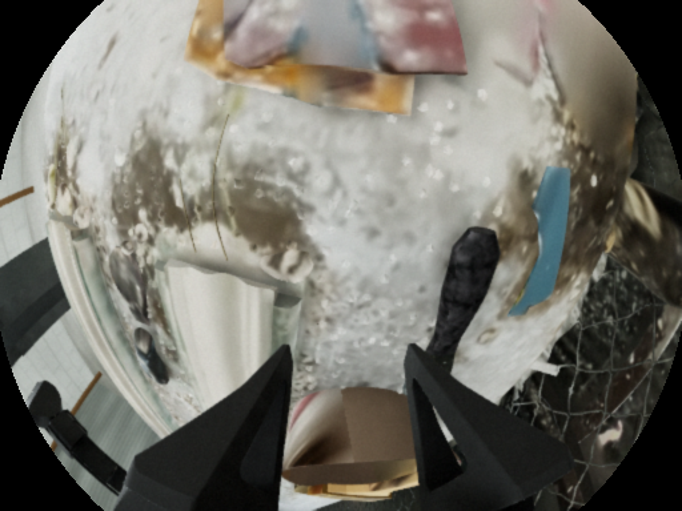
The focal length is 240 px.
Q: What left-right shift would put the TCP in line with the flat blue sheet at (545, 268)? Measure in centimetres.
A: 15.3 centimetres to the right
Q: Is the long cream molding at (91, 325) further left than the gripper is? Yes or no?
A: Yes
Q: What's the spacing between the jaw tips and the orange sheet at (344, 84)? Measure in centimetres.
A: 12.6 centimetres
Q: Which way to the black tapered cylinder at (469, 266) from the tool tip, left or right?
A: Right
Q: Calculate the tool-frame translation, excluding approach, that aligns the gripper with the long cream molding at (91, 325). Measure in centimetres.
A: 31.1 centimetres to the left, then 7.0 centimetres down
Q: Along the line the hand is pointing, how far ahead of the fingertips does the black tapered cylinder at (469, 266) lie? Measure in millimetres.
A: 33 millimetres
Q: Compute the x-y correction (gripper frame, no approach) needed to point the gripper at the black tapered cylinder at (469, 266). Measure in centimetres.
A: 6.5 centimetres to the right, then 2.5 centimetres up
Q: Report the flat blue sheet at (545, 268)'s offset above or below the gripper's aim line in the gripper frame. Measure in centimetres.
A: 1.3 centimetres up
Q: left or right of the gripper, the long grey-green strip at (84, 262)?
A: Left
